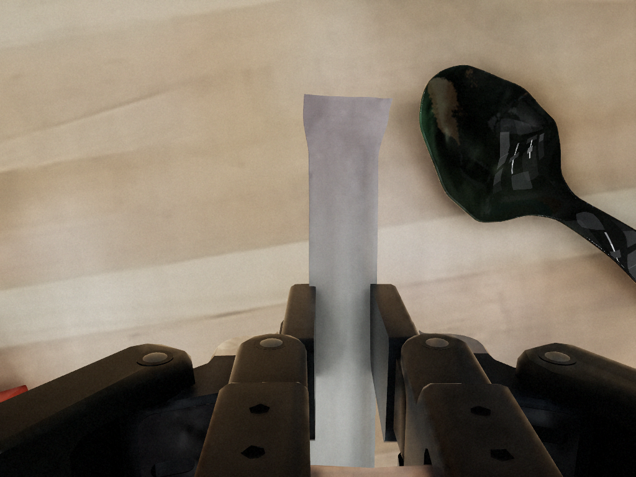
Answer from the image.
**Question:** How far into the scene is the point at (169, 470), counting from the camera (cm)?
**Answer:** 9.2 cm from the camera.

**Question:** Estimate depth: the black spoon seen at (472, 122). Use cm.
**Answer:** Maybe 24.2 cm.

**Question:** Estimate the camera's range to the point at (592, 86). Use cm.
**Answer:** 25.4 cm from the camera.

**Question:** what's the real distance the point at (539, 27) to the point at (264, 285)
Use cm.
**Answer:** Around 16.5 cm.

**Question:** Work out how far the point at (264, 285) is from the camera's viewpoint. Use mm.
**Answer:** It's about 265 mm away.

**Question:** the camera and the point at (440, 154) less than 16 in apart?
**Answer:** yes

